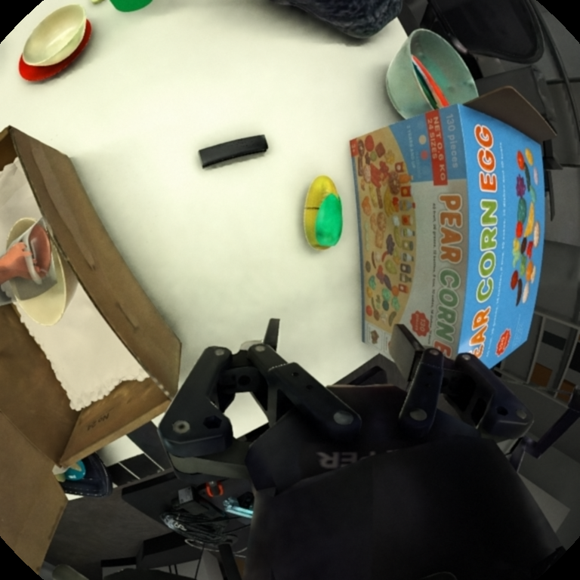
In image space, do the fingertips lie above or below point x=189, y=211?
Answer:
Below.
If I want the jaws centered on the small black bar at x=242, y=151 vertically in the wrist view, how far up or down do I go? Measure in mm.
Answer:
Up 137 mm.
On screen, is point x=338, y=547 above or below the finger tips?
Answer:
Below.
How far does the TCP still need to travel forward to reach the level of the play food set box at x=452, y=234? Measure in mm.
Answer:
43 mm.
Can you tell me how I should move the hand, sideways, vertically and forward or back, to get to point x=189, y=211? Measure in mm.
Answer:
Left 134 mm, up 80 mm and forward 92 mm.
